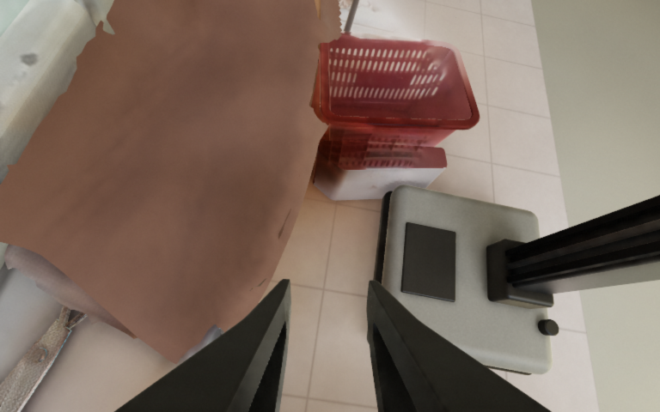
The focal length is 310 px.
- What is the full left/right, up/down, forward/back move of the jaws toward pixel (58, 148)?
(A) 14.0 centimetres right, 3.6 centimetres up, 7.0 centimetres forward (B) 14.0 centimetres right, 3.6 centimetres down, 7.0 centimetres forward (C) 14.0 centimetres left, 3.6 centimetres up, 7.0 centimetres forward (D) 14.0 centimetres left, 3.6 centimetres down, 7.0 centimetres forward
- (C)
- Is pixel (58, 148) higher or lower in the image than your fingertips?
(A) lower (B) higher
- (B)
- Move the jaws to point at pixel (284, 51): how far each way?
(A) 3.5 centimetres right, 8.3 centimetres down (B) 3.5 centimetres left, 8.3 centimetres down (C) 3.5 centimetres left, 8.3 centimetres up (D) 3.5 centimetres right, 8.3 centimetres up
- (C)
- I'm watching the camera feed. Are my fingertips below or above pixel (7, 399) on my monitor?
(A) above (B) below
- (A)
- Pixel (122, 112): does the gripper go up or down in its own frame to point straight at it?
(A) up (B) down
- (A)
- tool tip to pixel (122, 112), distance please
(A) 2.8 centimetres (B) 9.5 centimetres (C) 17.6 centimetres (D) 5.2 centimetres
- (C)
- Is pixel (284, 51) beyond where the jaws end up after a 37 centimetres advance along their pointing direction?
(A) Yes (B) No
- (B)
